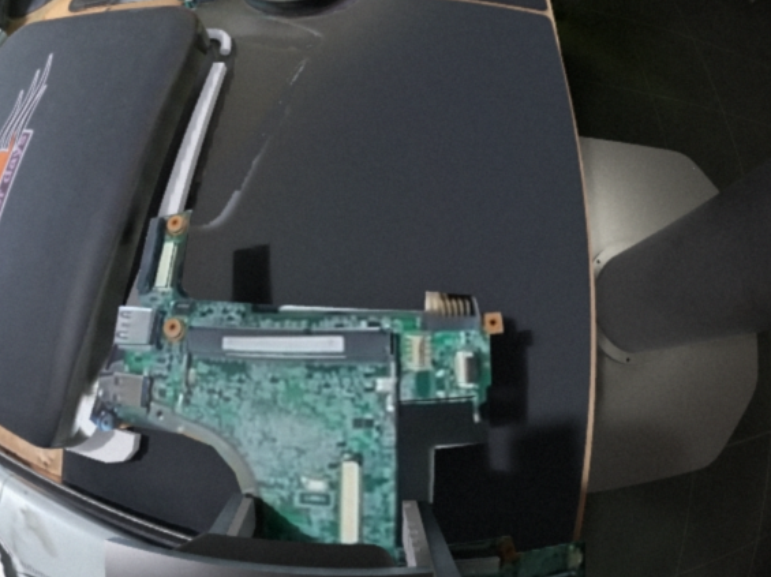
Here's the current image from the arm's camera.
(1) how far in front of the tool tip is the white curved-end bar at (175, 198), along the approach
A) 4.4 cm
B) 9.1 cm
Solution: B
(2) Operator question: how far should I jog the arm left/right and up/down to center on the white curved-end bar at (175, 198)?
A) left 8.5 cm and down 11.0 cm
B) right 8.5 cm and down 11.0 cm
C) left 8.5 cm and up 11.0 cm
D) right 8.5 cm and up 11.0 cm
Solution: C
